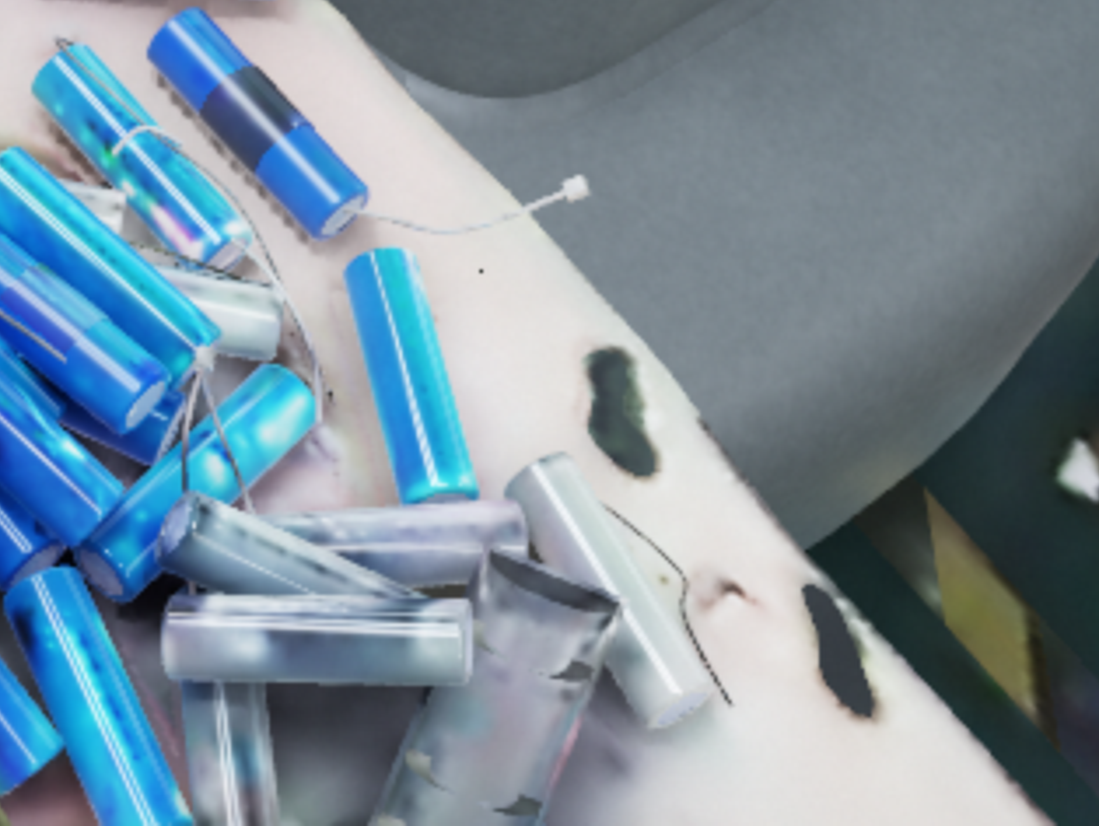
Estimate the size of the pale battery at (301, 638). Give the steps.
Actual size ~ 6.5 cm
Endpoints: (161, 636), (472, 642)
Size in the image = sqrt((472 - 161)**2 + (642 - 636)**2) = 311 px
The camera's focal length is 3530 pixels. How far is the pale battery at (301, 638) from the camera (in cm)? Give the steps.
Depth = focal length * actual size / size in the image = 3530 * 6.5 / 311 = 73.8 cm
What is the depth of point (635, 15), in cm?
137.2
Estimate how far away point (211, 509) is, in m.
0.746
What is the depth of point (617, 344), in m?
0.836
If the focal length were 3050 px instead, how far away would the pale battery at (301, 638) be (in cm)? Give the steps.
Depth = focal length * actual size / size in the image = 3050 * 6.5 / 311 = 63.7 cm
